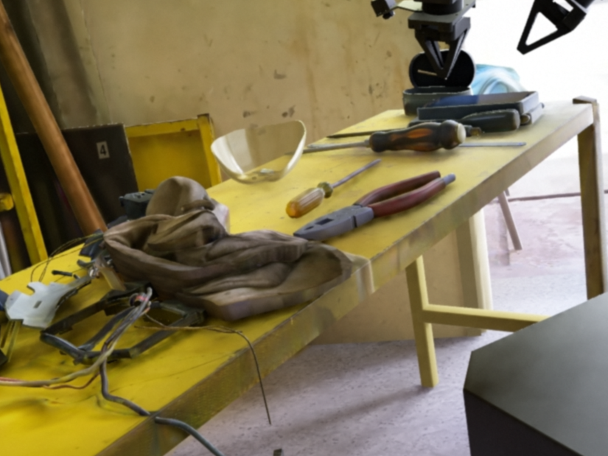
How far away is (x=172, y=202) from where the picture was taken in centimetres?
62.6

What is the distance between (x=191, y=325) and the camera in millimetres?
523

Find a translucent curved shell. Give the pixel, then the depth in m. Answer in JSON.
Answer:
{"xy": [259, 150], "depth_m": 0.939}

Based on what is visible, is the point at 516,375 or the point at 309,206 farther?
the point at 516,375

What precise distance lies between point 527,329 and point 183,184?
0.51 metres

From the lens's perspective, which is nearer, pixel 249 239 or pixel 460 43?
pixel 249 239

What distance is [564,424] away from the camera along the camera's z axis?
0.74m

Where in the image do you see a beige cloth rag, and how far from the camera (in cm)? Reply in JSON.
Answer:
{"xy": [207, 269], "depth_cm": 54.1}

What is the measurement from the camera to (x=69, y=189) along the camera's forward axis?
1.43 metres

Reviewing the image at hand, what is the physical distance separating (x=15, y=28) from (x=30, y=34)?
0.03m

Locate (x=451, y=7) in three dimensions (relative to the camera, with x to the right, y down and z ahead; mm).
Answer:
(200, -299, 1058)

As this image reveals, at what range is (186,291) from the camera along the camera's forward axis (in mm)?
541

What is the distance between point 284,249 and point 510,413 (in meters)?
0.34

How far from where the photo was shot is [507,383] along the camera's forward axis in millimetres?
828

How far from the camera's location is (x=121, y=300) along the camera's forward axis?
552 mm

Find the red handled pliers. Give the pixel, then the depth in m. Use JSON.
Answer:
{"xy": [399, 193], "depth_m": 0.744}

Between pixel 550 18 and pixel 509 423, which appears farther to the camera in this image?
pixel 550 18

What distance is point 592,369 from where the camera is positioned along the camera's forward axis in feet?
2.70

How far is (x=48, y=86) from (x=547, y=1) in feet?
3.08

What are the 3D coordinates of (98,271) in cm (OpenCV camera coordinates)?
(-16.3, 3.5, 62.6)
